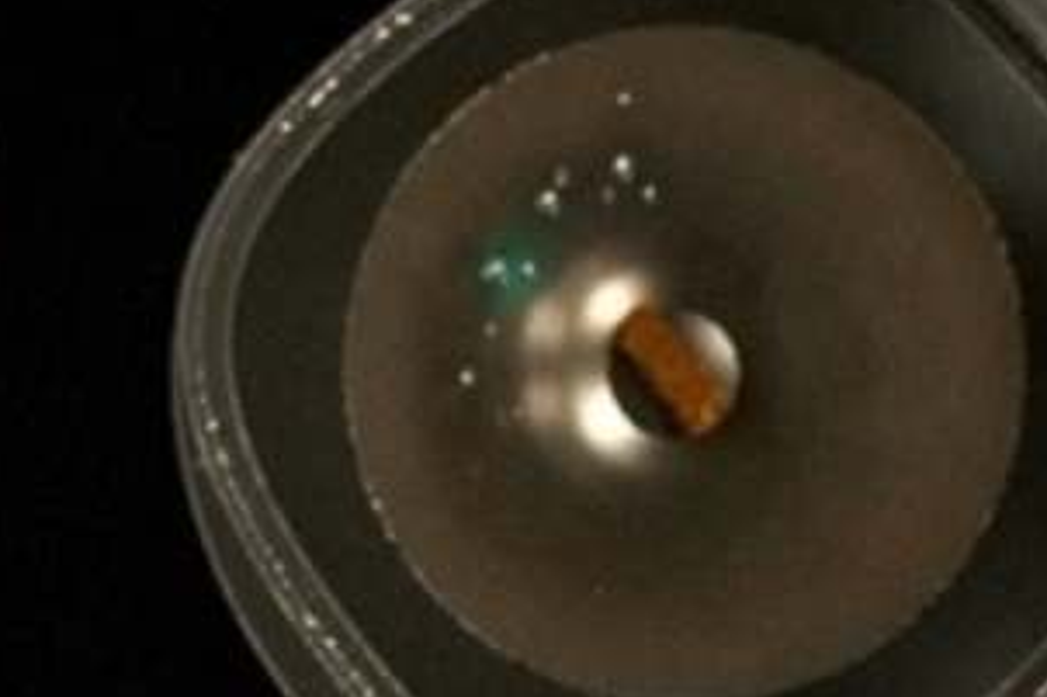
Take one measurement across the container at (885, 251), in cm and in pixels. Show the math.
Real size ≈ 12.8 cm
Edge pixels: (344, 365), (1025, 365)
Size in pixels = 1025 − 344 = 681 px
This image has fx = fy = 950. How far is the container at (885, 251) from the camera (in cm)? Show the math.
Depth = focal length × real size ÷ size in pixels = 950 × 12.8 ÷ 681 = 17.9 cm
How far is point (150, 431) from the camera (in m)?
0.220
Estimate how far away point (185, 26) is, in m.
0.238
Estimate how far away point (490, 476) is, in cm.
19.6
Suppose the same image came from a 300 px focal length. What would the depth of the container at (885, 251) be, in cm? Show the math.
Depth = focal length × real size ÷ size in pixels = 300 × 12.8 ÷ 681 = 5.6 cm
